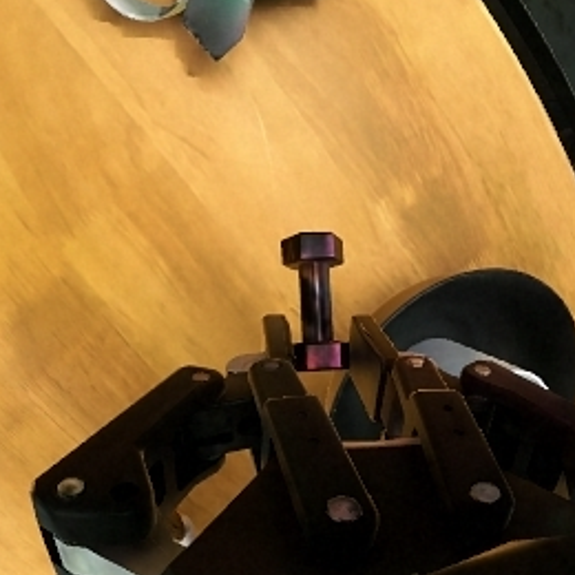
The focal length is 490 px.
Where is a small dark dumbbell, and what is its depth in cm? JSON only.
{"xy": [312, 357], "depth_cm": 16.0}
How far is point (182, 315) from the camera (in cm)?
27.7
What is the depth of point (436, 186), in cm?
27.3
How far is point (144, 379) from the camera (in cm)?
28.4
